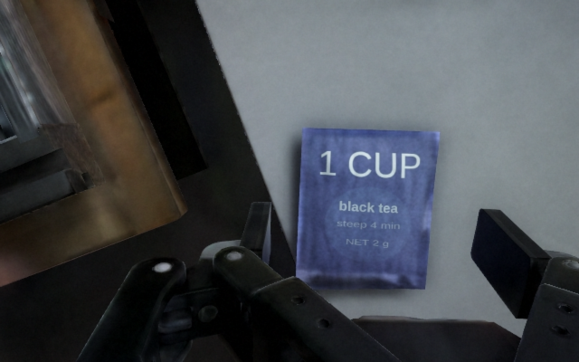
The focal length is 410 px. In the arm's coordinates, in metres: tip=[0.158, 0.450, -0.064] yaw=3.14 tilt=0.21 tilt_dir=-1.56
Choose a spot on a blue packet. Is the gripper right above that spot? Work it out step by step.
Blue packet: at (357, 204)
Going straight down, the gripper lands at: (358, 203)
Offset right in the picture ≈ 0.000 m
Offset up in the picture ≈ -0.001 m
Picture right, in the arm's axes = (cos(yaw), sin(yaw)) = (cos(3.14), sin(3.14)) = (-1.000, 0.002)
Picture up, in the arm's axes = (-sin(yaw), cos(yaw)) = (-0.002, -1.000)
Move = offset right * picture right + offset up * picture up = 0.000 * (-1.000, 0.002) + (-0.001) * (-0.002, -1.000) = (0.000, 0.001) m
Target = tip + move = (0.158, 0.450) + (0.000, 0.001) = (0.158, 0.451) m
Distance to move = sqrt(0.000^2 + 0.001^2) = 0.001 m
Lined up (within 0.02 m)? 0.001 < 0.02, so yes
